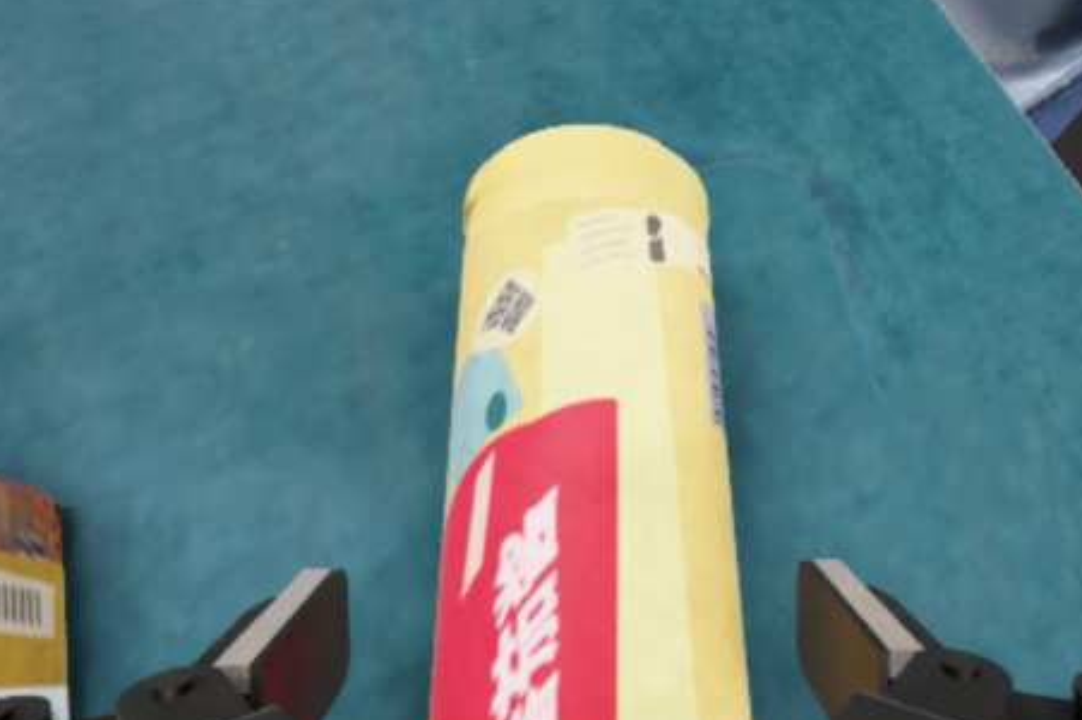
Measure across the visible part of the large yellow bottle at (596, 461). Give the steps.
Physical span ≈ 5.4 cm
Opposite edges: (449, 460), (726, 462)
Apparent span = √((726 − 449)² + (462 − 460)²) = 277 px
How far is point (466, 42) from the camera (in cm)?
24.7
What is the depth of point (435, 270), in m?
0.21
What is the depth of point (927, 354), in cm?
20.1
